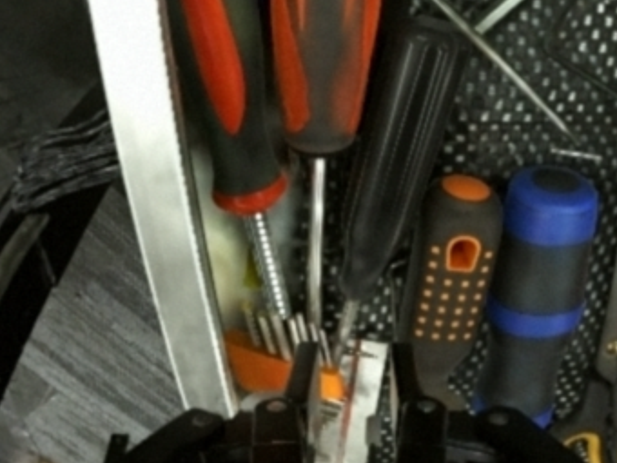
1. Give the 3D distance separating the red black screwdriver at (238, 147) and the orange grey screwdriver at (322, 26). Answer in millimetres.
approx. 51 millimetres
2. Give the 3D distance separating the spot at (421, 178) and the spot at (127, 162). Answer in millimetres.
approx. 91 millimetres
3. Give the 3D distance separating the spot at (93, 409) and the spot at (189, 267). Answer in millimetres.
approx. 1355 millimetres
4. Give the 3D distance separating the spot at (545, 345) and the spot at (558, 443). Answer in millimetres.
approx. 94 millimetres
